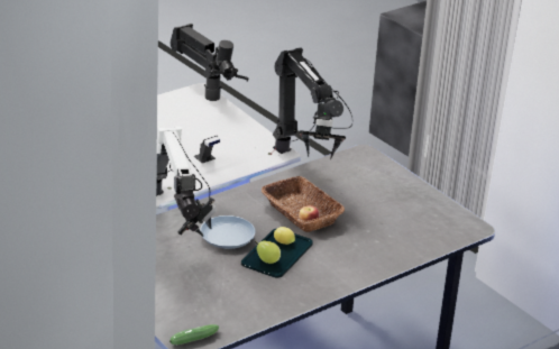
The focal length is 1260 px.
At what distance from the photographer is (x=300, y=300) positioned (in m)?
4.213

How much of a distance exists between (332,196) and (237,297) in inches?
29.52

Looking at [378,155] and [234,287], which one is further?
[378,155]

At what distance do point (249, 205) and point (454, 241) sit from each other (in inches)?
30.20

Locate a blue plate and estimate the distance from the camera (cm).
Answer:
(223,230), 454.5 cm

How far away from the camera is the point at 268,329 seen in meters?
4.076

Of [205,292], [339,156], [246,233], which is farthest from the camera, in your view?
[339,156]

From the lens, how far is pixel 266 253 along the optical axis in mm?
4340

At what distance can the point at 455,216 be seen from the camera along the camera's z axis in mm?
4713

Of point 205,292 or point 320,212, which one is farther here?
point 320,212

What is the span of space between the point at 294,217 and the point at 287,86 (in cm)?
60.4

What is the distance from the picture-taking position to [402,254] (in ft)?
14.691

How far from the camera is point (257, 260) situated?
438.9 cm

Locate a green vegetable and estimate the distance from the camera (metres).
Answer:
(182, 337), 3.959 metres

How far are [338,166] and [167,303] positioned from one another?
111.9 cm

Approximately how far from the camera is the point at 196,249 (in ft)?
14.565

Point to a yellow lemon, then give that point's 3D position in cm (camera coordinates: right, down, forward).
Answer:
[281,232], at (0.6, 20.6, 445.6)

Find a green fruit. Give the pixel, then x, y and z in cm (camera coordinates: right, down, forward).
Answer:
(266, 251), at (-4.4, 26.7, 434.0)

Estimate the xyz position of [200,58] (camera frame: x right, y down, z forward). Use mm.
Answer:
(-335, -489, 5331)

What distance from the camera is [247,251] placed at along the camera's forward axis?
14.576 ft

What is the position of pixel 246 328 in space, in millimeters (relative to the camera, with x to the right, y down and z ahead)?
(-107, 496, 4068)

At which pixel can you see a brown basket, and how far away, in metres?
[302, 195], 4.757 metres
